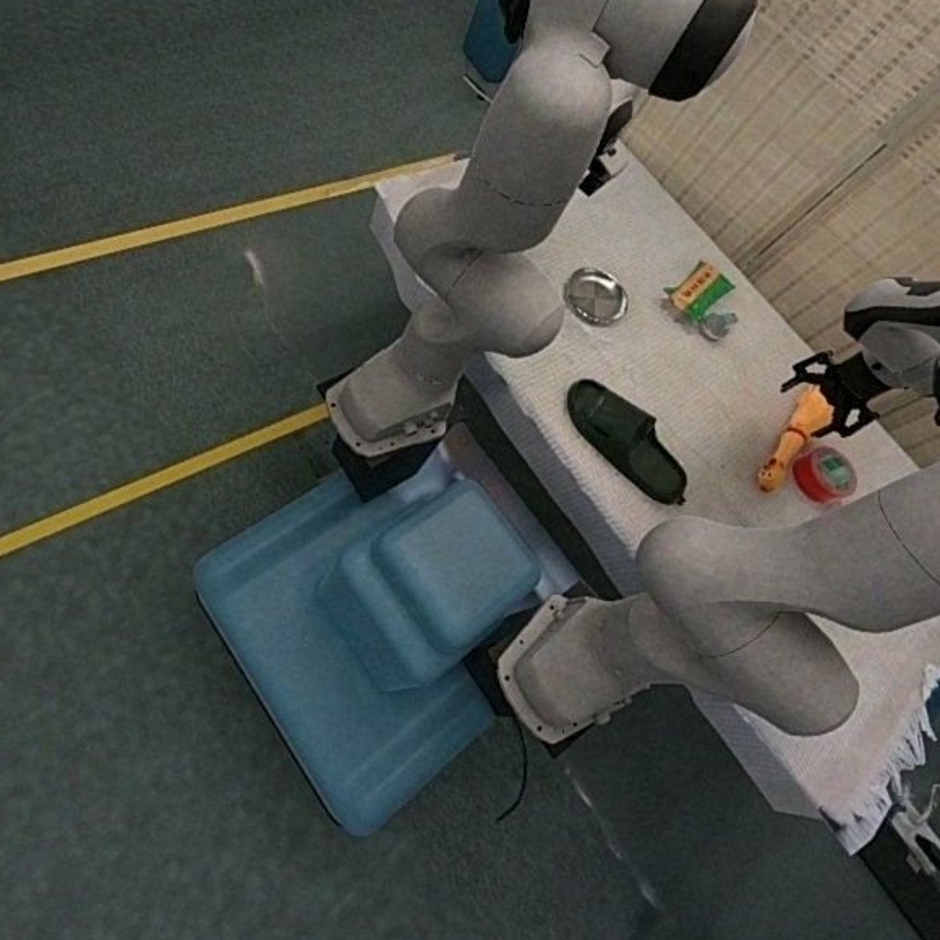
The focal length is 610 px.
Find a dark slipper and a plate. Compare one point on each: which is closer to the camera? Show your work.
Dark slipper: pixel (647, 469), depth ≈ 110.7 cm
Plate: pixel (595, 299), depth ≈ 127.3 cm
Comparison: 110.7 < 127.3
Closer to the camera: dark slipper
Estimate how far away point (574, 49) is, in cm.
50.3
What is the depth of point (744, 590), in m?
0.592
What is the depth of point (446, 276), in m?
0.745
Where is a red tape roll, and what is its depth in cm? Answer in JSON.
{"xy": [841, 467], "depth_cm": 119.4}
